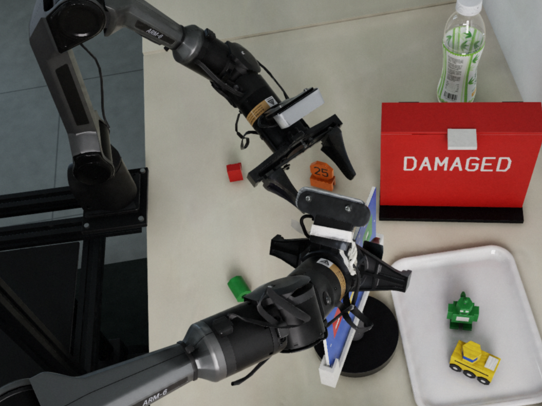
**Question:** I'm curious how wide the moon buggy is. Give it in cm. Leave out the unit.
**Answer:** 6.2

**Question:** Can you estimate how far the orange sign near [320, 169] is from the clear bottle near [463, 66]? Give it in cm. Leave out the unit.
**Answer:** 29.7

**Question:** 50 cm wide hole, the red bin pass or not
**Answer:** Yep.

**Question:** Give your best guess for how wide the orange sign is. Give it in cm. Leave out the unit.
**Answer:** 4.2

